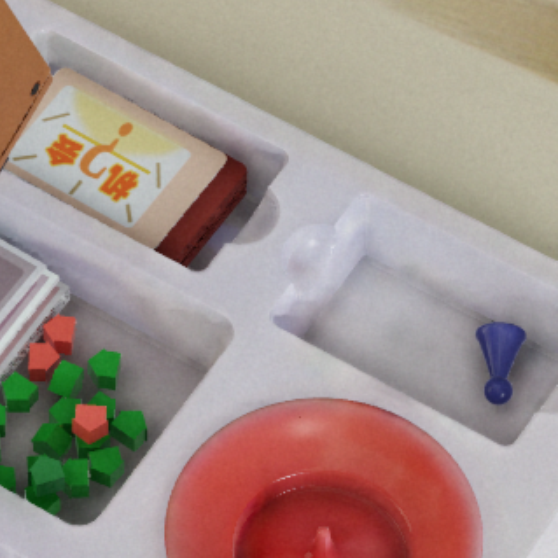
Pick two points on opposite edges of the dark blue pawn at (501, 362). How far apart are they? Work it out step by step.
Physical size ≈ 2.8 cm
Edges: (501, 322), (501, 405)
Size in the image = 405 − 322 = 83 px
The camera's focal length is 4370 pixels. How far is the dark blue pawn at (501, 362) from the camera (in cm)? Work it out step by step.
Depth = focal length × physical size / size in the image = 4370 × 2.8 / 83 = 147.4 cm
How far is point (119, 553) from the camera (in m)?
1.40
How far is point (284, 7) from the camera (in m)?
1.56
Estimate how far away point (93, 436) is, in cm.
144.7
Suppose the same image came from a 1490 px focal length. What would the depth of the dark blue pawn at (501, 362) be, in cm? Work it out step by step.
Depth = focal length × physical size / size in the image = 1490 × 2.8 / 83 = 50.3 cm
